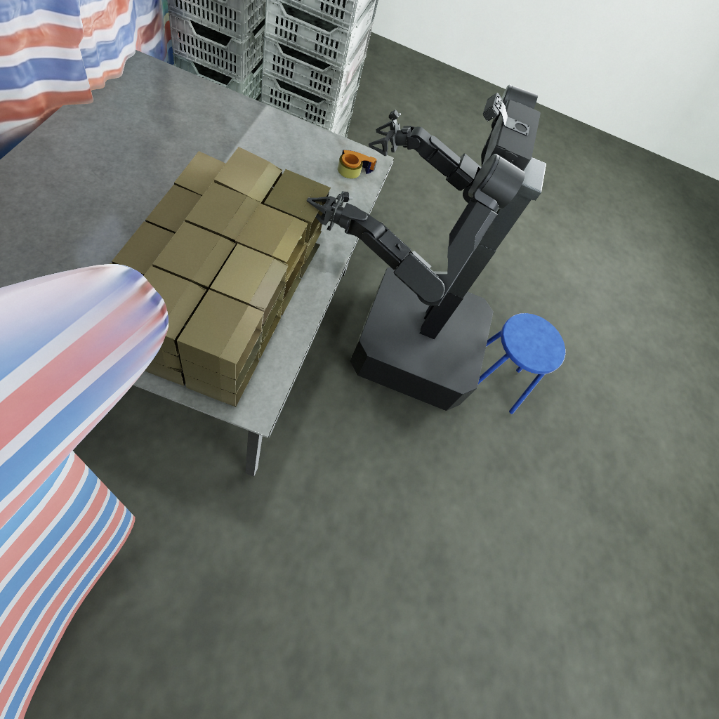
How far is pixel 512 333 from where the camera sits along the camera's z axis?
7.412 feet

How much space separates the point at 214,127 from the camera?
2032mm

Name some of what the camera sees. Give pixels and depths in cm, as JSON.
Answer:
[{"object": "brown cardboard box", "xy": [280, 197], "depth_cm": 153.4}]

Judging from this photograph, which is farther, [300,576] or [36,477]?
[300,576]

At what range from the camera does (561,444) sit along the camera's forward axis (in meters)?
2.552

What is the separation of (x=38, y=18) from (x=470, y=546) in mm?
2607

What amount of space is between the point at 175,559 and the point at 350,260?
1770 millimetres

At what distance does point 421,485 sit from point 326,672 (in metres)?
0.848

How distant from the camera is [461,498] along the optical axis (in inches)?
90.21

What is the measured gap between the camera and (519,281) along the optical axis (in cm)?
304.9

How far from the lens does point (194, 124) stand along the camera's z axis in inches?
79.28

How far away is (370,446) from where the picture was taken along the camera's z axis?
7.586 ft

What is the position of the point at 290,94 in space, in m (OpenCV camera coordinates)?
(-0.329, -1.263, 2.313)

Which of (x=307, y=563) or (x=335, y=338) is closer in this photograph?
(x=307, y=563)

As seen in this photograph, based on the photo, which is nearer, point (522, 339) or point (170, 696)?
point (170, 696)

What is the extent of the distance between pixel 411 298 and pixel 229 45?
58.43 inches

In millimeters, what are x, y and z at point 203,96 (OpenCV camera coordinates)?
(-678, -1141, 2106)

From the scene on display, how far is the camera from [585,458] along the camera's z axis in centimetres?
254.6
